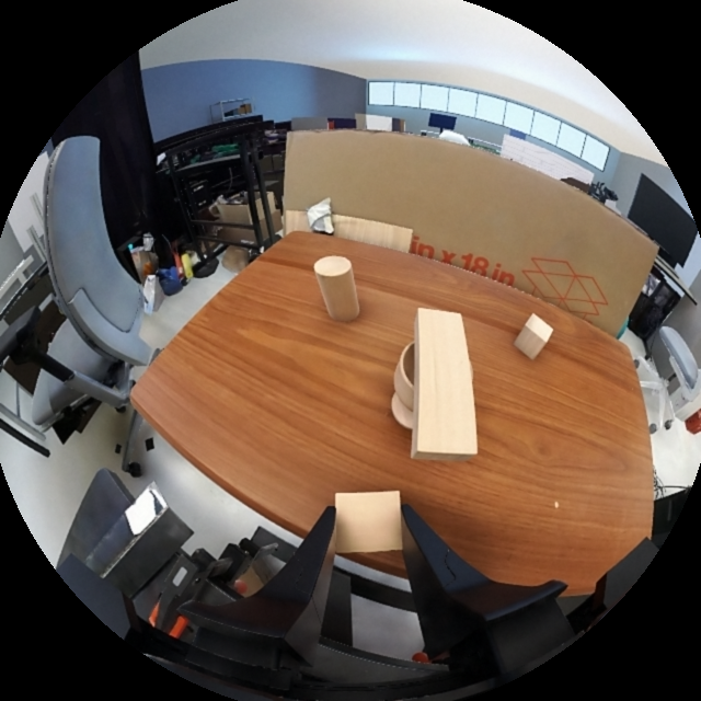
Quick one: how much further out is the office chair located at (108,323) than the wooden rectangular block located at (456,428)? Use m.

0.322

Quick one: how much further out is the spot at (129,360) than the wooden cylinder located at (341,296)? Use m.

0.285

Quick one: how much further out is the wooden cube located at (533,330) than the spot at (254,458)? Use m.

0.036

